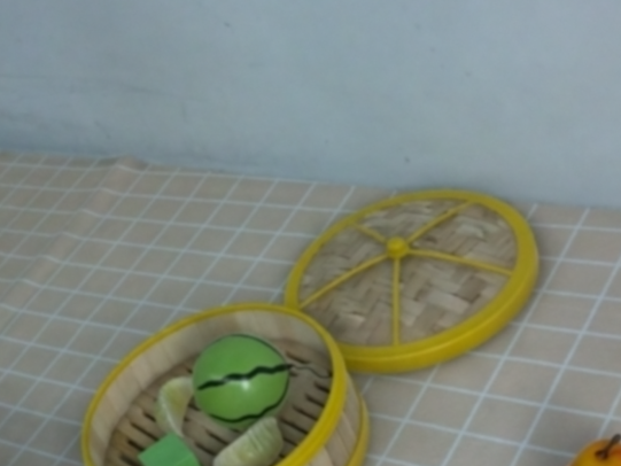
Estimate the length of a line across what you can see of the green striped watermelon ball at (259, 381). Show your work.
Physical size: about 7.0 cm
Edges: (227, 334), (278, 410)
Size in pixels = sqrt((278 - 227)^2 + (410 - 334)^2) = 92 px
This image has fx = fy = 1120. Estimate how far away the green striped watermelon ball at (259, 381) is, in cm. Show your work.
Depth = focal length * physical size / size in pixels = 1120 * 7.0 / 92 = 85.2 cm
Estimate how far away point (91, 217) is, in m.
1.266
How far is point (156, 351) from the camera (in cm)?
96.3
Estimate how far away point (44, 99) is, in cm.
134.9
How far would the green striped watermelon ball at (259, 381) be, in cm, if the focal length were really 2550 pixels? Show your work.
Depth = focal length * physical size / size in pixels = 2550 * 7.0 / 92 = 194.0 cm
